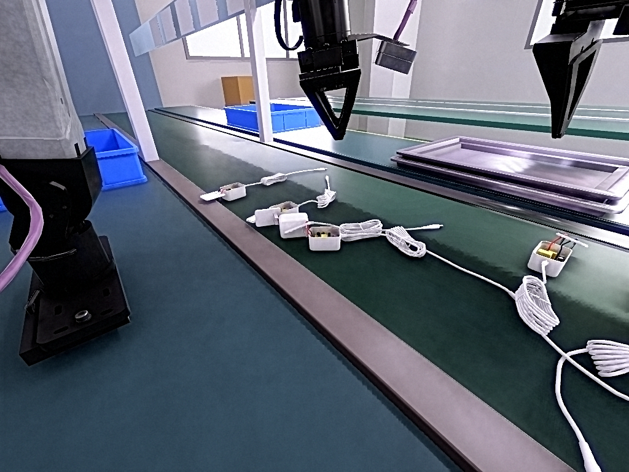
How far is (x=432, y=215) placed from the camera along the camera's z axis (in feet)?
1.714

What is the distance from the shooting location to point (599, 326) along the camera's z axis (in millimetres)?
286

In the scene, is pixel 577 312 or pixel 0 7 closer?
pixel 0 7

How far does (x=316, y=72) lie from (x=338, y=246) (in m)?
0.229

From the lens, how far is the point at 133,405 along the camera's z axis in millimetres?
229

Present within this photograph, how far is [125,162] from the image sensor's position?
70.4 cm

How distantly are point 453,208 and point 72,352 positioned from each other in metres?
0.611

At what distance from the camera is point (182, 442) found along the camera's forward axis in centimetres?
20.5

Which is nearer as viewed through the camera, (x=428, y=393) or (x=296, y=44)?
(x=428, y=393)

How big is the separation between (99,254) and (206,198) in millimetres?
281

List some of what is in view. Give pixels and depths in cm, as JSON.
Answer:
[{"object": "tray", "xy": [509, 160], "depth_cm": 73.0}]

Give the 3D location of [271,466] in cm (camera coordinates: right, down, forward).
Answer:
(-3.0, 16.0, 19.1)

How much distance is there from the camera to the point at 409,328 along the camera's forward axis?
0.951 ft

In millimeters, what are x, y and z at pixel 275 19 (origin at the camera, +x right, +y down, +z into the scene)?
(-41, -229, 291)

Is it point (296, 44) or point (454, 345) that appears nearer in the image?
point (454, 345)

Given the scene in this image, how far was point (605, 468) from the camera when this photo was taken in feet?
0.603

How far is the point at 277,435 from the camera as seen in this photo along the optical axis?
0.207 m

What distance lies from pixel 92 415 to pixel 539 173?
0.851 meters
